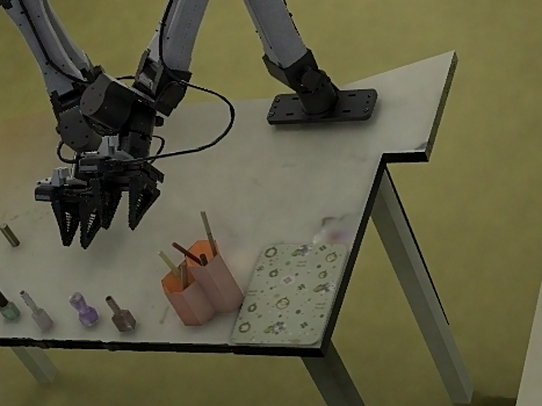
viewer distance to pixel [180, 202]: 2.3 m
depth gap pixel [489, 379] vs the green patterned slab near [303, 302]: 0.7 m
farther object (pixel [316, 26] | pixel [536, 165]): Pixel [316, 26]
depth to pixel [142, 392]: 3.1 m
